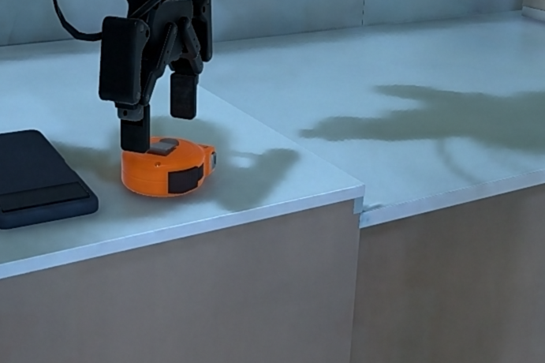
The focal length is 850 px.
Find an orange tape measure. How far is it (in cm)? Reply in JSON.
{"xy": [165, 174], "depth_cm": 65.4}
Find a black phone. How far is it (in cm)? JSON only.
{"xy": [24, 167], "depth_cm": 68.6}
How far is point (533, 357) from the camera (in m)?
0.95
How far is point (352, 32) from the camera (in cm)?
134.9
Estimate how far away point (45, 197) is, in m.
0.63
